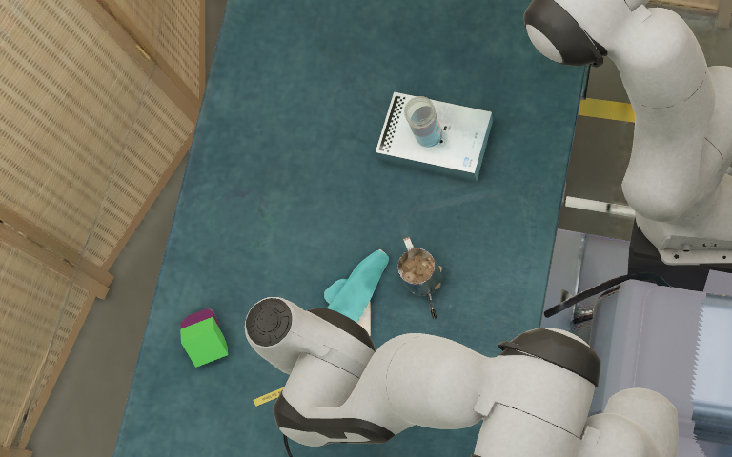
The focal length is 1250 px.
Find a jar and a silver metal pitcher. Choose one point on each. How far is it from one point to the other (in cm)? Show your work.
Jar: pixel (426, 139), depth: about 218.4 cm
Silver metal pitcher: pixel (426, 287), depth: about 214.5 cm
Offset across the image: about 25.7 cm
Depth offset = 218.4 - 214.5 = 3.9 cm
Distance = sqrt(offset across the image^2 + depth offset^2) = sqrt(25.7^2 + 3.9^2) = 26.0 cm
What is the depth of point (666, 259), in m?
2.106
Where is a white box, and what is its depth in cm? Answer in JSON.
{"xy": [467, 129], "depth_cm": 221.9}
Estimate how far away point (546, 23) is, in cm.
156.9
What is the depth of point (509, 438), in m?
1.392
